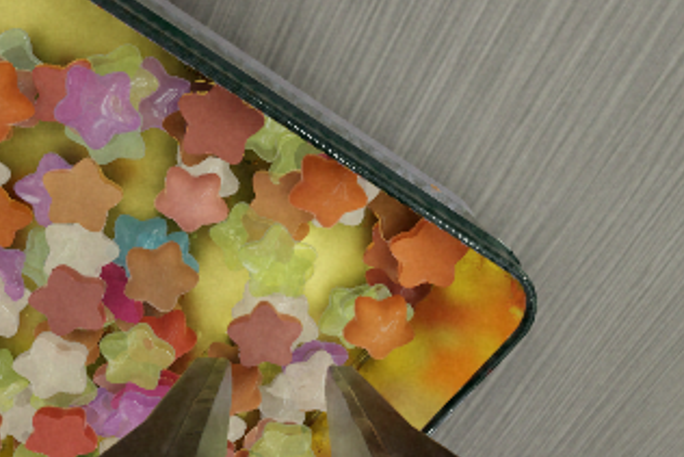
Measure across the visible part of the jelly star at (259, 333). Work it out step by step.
True span ~ 2.0 cm
Edges: (227, 333), (300, 333)
Span in the image = 300 - 227 = 73 px
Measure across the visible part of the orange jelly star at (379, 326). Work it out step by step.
True span ~ 1.9 cm
Edges: (342, 329), (410, 325)
Span in the image = sqrt((410 - 342)**2 + (329 - 325)**2) = 68 px
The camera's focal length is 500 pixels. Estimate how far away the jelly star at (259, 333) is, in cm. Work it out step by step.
Depth = focal length * true span / span in the image = 500 * 2.0 / 73 = 13.7 cm
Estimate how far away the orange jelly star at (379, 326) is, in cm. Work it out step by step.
Depth = focal length * true span / span in the image = 500 * 1.9 / 68 = 14.0 cm
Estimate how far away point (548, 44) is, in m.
0.13
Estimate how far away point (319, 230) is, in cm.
14.7
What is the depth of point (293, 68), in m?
0.13
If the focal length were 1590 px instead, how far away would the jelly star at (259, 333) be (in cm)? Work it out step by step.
Depth = focal length * true span / span in the image = 1590 * 2.0 / 73 = 43.6 cm
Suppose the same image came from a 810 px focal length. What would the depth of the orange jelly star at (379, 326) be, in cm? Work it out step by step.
Depth = focal length * true span / span in the image = 810 * 1.9 / 68 = 22.6 cm
